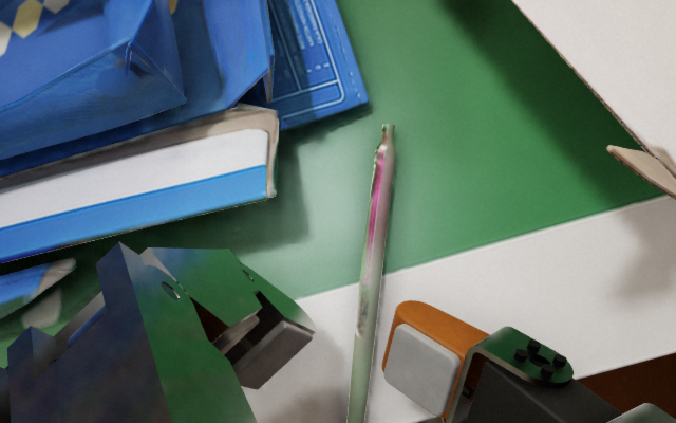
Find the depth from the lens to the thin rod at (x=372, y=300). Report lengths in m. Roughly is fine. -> Approximately 0.24 m
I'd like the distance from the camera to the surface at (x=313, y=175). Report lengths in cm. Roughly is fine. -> Approximately 26 cm
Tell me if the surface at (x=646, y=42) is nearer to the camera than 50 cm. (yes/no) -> Yes
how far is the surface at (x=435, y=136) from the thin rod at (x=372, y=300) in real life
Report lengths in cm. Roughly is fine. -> Approximately 7 cm
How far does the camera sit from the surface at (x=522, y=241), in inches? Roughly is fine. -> Approximately 10 in
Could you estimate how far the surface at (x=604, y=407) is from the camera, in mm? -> Approximately 177 mm
